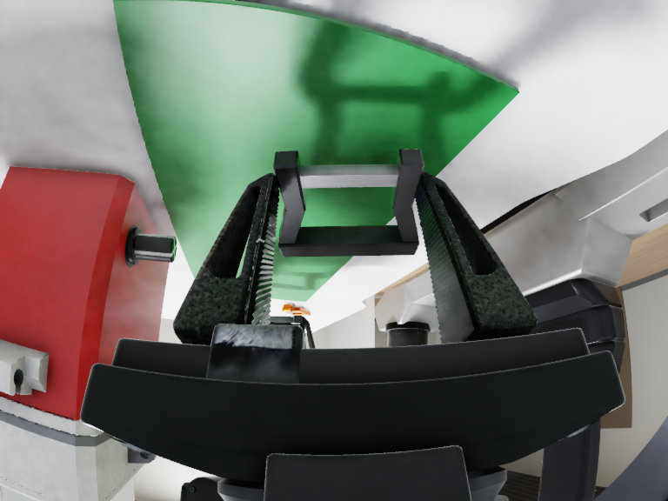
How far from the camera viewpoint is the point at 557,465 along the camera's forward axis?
0.275 metres

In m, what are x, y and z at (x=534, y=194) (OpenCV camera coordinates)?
(0.128, -0.036, 0.183)

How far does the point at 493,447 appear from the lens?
0.042 metres

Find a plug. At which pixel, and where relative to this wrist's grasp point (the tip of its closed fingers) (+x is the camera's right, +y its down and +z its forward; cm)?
(156, 244), offset (-11.5, 2.3, 6.4)

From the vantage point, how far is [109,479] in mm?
129

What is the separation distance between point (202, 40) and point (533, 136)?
14.8 centimetres

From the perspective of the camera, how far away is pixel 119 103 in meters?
0.117

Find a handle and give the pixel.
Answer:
[404, 197]

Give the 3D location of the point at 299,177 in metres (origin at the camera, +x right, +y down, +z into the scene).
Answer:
(-0.012, -0.025, 0.114)

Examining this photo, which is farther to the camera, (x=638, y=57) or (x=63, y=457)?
(x=63, y=457)

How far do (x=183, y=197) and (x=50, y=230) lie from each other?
0.290 feet

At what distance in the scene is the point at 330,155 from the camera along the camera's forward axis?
0.504ft

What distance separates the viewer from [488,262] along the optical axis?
0.288 ft

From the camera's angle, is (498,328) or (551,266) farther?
(551,266)

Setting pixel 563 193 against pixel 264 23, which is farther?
pixel 563 193

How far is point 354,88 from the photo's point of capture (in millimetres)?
114

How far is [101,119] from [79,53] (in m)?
0.042

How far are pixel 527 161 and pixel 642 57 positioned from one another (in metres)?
0.085

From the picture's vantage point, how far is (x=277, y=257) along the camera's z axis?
290 mm
